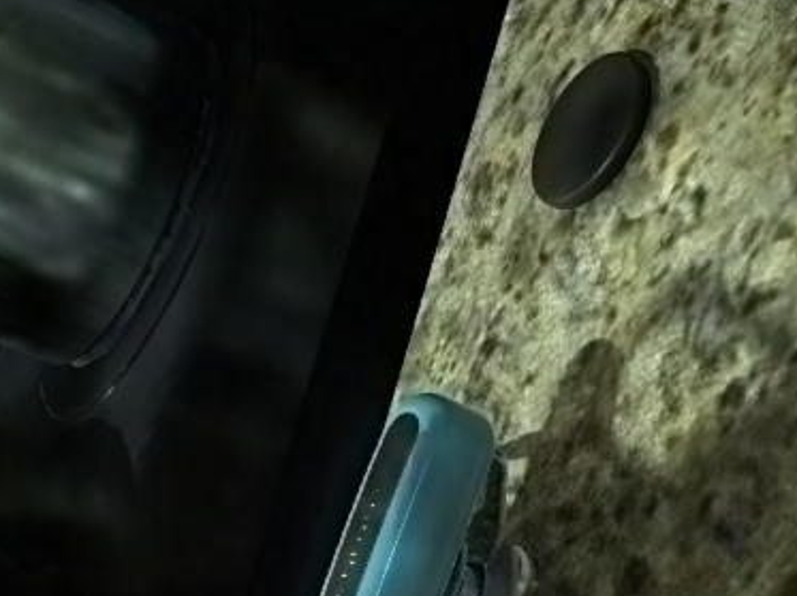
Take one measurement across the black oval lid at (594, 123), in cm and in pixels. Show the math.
Physical size ≈ 4.8 cm
Edges: (553, 207), (630, 53)
Size in the image = √((630 - 553)² + (207 - 53)²) = 172 px
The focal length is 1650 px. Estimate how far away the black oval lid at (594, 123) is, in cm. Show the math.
Distance from the camera = focal length · physical size / size in the image = 1650 · 4.8 / 172 = 46.0 cm
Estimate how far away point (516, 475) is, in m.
0.473
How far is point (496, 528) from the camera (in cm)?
43.1
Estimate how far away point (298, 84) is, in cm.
69.9
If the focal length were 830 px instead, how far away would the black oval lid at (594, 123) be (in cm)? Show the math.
Distance from the camera = focal length · physical size / size in the image = 830 · 4.8 / 172 = 23.2 cm
